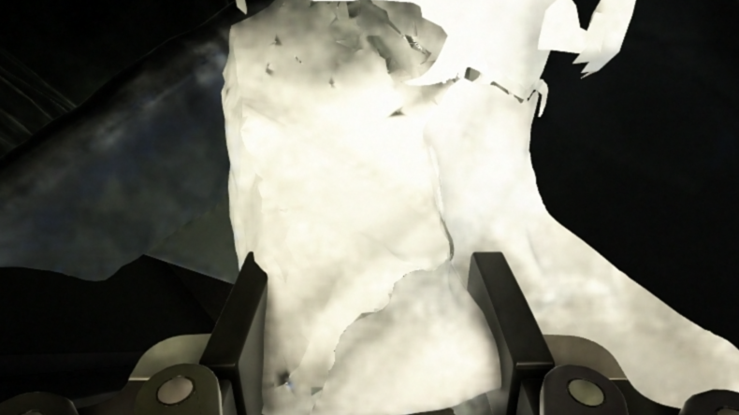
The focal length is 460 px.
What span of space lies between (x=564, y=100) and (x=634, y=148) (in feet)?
0.24

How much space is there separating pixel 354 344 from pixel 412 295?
0.54 inches

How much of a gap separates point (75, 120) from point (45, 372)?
20.5 centimetres

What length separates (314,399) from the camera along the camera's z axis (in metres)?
0.09

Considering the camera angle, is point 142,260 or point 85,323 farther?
point 142,260

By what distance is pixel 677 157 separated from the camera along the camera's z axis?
274 millimetres

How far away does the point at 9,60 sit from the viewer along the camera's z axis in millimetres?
484

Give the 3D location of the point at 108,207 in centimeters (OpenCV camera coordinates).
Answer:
(-13.9, 0.0, 24.6)

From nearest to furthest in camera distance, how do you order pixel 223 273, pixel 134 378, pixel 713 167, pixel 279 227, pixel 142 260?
1. pixel 134 378
2. pixel 279 227
3. pixel 713 167
4. pixel 223 273
5. pixel 142 260

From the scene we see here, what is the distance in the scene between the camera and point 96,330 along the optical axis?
37.7cm

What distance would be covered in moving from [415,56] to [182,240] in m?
0.35

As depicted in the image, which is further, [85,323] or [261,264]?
[85,323]

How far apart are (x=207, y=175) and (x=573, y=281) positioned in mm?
234

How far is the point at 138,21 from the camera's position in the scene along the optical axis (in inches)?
23.70

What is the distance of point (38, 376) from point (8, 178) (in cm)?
18.1

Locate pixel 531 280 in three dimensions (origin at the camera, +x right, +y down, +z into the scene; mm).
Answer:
(45, 20, 127)

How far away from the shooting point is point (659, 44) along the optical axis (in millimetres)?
263

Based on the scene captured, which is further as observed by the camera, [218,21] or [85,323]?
[85,323]

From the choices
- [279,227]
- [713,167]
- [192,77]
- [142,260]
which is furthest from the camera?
[142,260]

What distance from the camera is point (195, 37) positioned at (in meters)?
0.22

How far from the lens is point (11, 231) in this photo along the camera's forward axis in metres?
0.21

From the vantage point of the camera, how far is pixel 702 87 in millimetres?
246

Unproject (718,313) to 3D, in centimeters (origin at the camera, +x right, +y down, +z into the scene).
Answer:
(21.2, 6.5, 28.0)
